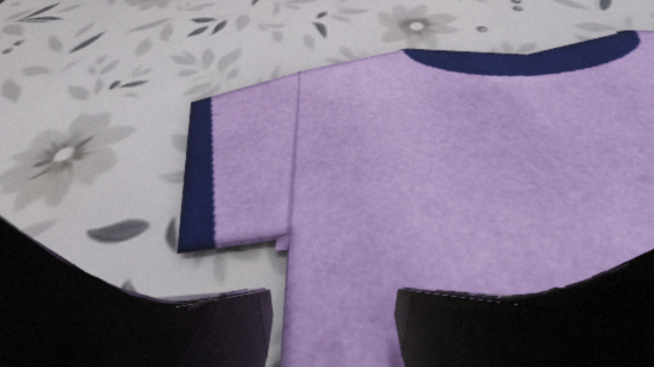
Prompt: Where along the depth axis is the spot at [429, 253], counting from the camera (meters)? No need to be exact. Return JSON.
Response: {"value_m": 0.15}

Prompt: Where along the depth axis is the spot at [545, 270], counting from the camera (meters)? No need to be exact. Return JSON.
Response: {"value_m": 0.14}

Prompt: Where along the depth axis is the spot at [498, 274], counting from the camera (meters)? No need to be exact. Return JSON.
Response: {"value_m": 0.14}

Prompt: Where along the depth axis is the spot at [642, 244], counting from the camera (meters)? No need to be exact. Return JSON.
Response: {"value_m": 0.14}

